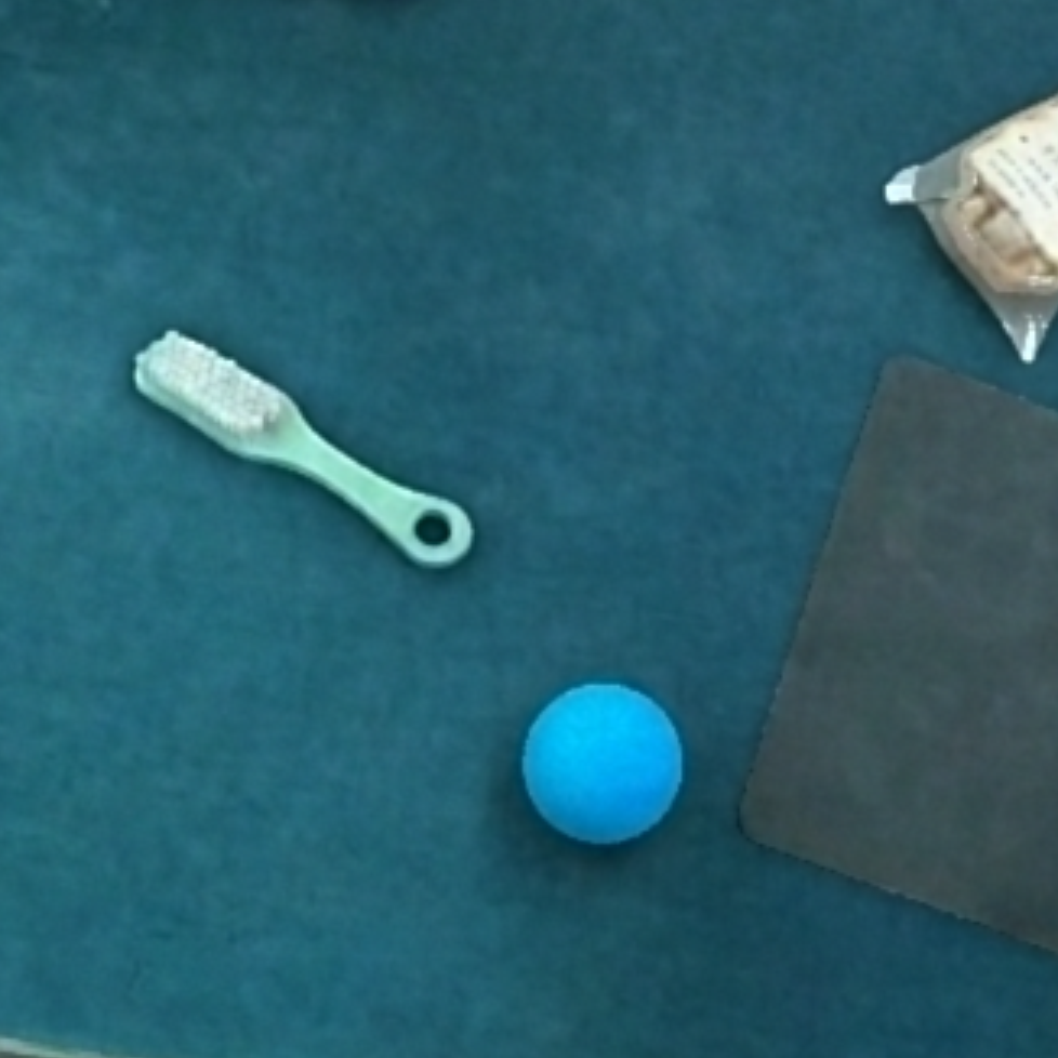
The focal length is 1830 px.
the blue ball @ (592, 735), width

The blue ball @ (592, 735) is roughly 2.5 in across.

